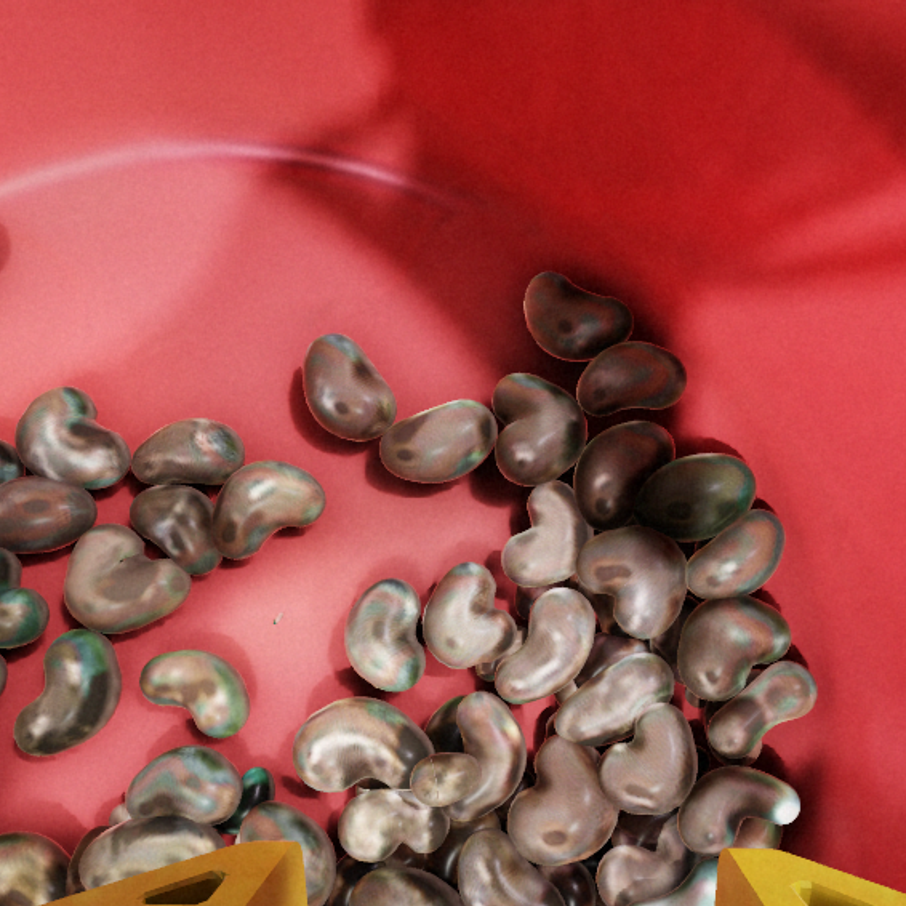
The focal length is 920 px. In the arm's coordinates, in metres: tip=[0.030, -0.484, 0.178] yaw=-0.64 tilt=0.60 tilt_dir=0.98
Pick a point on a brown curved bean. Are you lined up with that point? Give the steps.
Brown curved bean: pixel (125, 581)
Spot straight below the gripper: (535, 759)
Gap right in the picture ≈ -0.108 m
Gap up in the picture ≈ 0.044 m
Picture right, in the arm's axes = (cos(yaw), sin(yaw)) = (cos(-0.64), sin(-0.64)) = (0.802, -0.597)
Picture up, in the arm's axes = (-sin(yaw), cos(yaw)) = (0.597, 0.802)
Move = gap right · picture right + gap up · picture up = -0.108 · (0.802, -0.597) + 0.044 · (0.597, 0.802) = (-0.060, 0.100) m
Target = tip + move = (0.030, -0.484) + (-0.060, 0.100) = (-0.030, -0.384) m
Length of the move = √((-0.060)² + 0.100²) = 0.117 m
Lined up (within 0.02 m)? 0.117 ≥ 0.02, so no
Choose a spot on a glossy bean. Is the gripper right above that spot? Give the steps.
Glossy bean: pixel (352, 399)
Spot straight below the gripper: (535, 759)
Gap right in the picture ≈ -0.049 m
Gap up in the picture ≈ 0.094 m
Picture right, in the arm's axes = (cos(yaw), sin(yaw)) = (cos(-0.64), sin(-0.64)) = (0.802, -0.597)
Picture up, in the arm's axes = (-sin(yaw), cos(yaw)) = (0.597, 0.802)
Move = gap right · picture right + gap up · picture up = -0.049 · (0.802, -0.597) + 0.094 · (0.597, 0.802) = (0.017, 0.105) m
Target = tip + move = (0.030, -0.484) + (0.017, 0.105) = (0.047, -0.379) m
Length of the move = √(0.017² + 0.105²) = 0.106 m
Lined up (within 0.02 m)? 0.106 ≥ 0.02, so no
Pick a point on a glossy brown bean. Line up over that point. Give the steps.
Glossy brown bean: pixel (538, 405)
Spot straight below the gripper: (535, 759)
Gap right in the picture ≈ 0.001 m
Gap up in the picture ≈ 0.092 m
Picture right, in the arm's axes = (cos(yaw), sin(yaw)) = (cos(-0.64), sin(-0.64)) = (0.802, -0.597)
Picture up, in the arm's axes = (-sin(yaw), cos(yaw)) = (0.597, 0.802)
Move = gap right · picture right + gap up · picture up = 0.001 · (0.802, -0.597) + 0.092 · (0.597, 0.802) = (0.056, 0.073) m
Target = tip + move = (0.030, -0.484) + (0.056, 0.073) = (0.086, -0.411) m
Length of the move = √(0.056² + 0.073²) = 0.092 m
Already lined up (within 0.02 m)? 0.092 ≥ 0.02, so no
